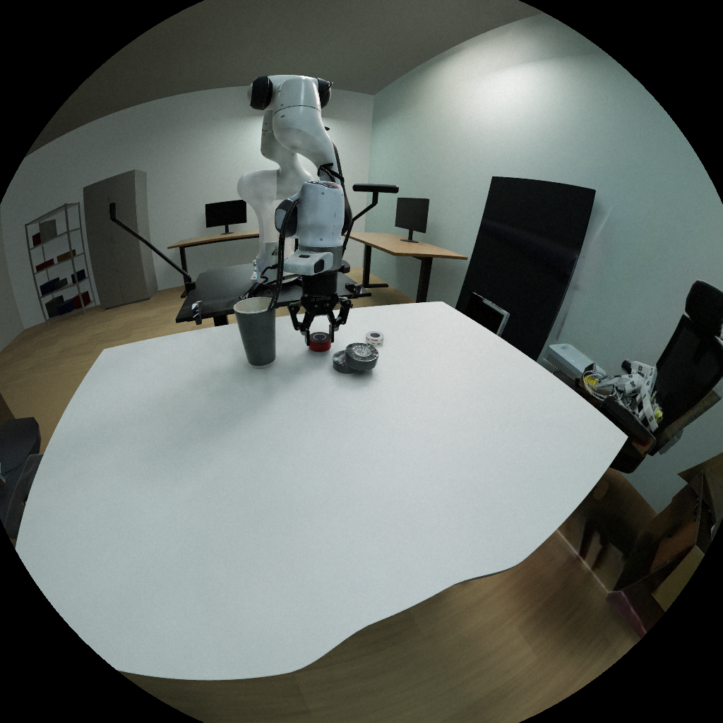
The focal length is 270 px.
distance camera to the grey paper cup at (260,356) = 0.529 meters
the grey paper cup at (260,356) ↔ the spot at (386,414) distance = 0.279 meters
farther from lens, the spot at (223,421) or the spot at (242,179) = The spot at (242,179)
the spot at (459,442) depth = 0.411 meters
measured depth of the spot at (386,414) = 0.461 meters
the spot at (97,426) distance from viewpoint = 0.342 meters
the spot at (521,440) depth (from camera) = 0.411 meters
